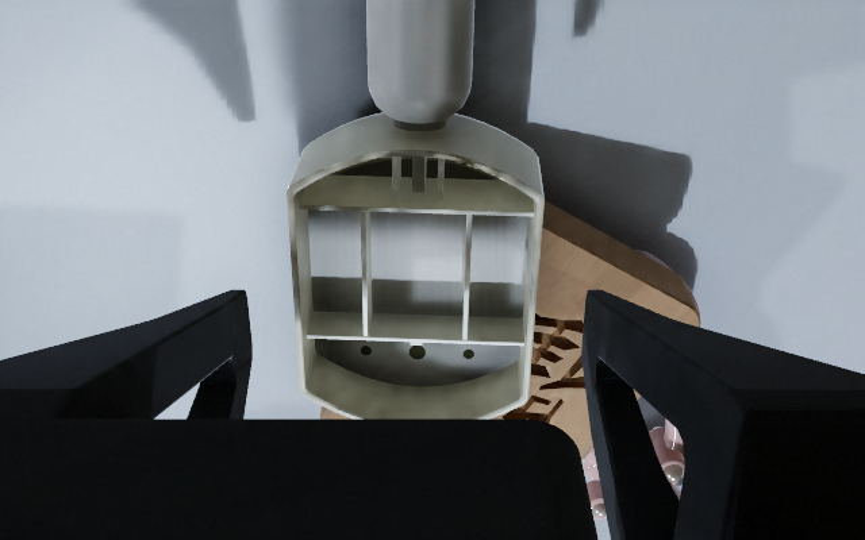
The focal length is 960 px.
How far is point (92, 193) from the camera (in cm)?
19.2
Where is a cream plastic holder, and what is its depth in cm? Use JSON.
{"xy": [422, 199], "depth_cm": 17.9}
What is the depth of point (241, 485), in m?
0.09
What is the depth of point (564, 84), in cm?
20.1
